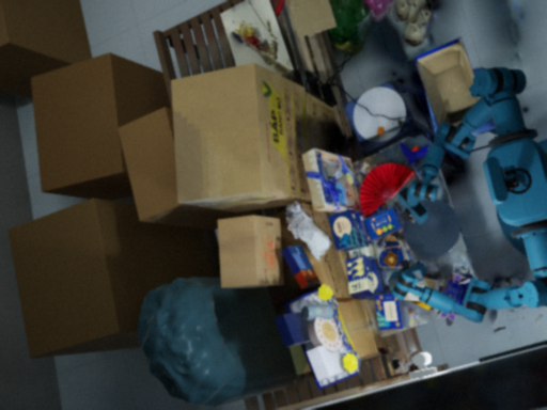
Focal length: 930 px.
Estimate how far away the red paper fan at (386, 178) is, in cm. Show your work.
Physical span ~ 25.5 cm
Edges: (360, 205), (401, 164)
Span in the image = sqrt((401 - 360)**2 + (205 - 164)**2) = 58 px
Depth = focal length * physical span / span in the image = 930 * 25.5 / 58 = 408.9 cm
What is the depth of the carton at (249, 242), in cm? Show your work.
Physical span ~ 28.7 cm
Edges: (248, 215), (252, 287)
Span in the image = sqrt((252 - 248)**2 + (287 - 215)**2) = 72 px
Depth = focal length * physical span / span in the image = 930 * 28.7 / 72 = 370.7 cm
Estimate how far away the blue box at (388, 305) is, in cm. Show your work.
Physical span ~ 16.3 cm
Edges: (386, 291), (392, 328)
Span in the image = sqrt((392 - 386)**2 + (328 - 291)**2) = 37 px
Depth = focal length * physical span / span in the image = 930 * 16.3 / 37 = 409.7 cm
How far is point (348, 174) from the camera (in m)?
4.06
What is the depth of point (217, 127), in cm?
373.1
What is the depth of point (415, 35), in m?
4.63
